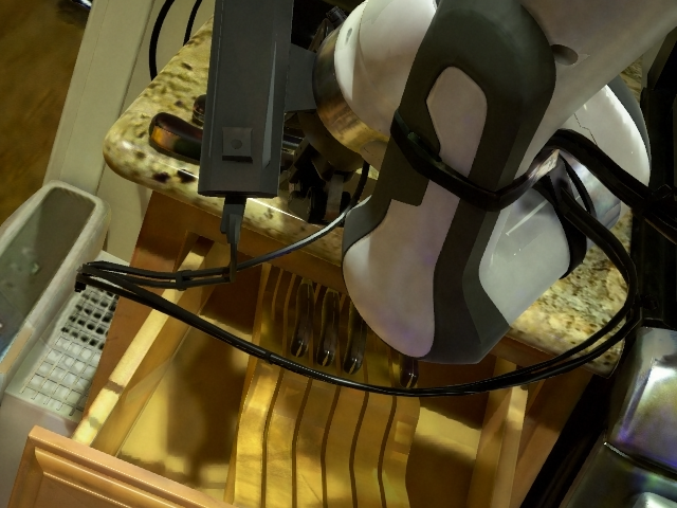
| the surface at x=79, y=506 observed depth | 0.87 m |
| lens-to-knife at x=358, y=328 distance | 1.15 m |
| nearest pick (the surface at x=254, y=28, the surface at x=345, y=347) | the surface at x=254, y=28 |
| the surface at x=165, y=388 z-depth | 1.12 m |
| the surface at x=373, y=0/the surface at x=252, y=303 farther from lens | the surface at x=252, y=303 |
